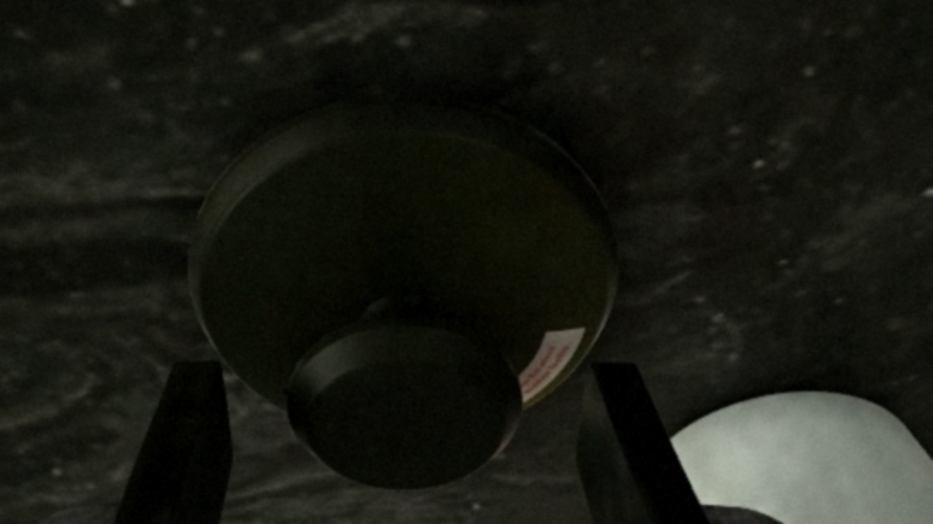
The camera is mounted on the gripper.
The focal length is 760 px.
up-down alignment to the point at [704, 130], tool frame: 34 mm up
the point at [704, 130] ahead of fingertips along the gripper's pointing direction: 31 mm
the point at [704, 130] side-to-side offset from the fingertips: 56 mm right
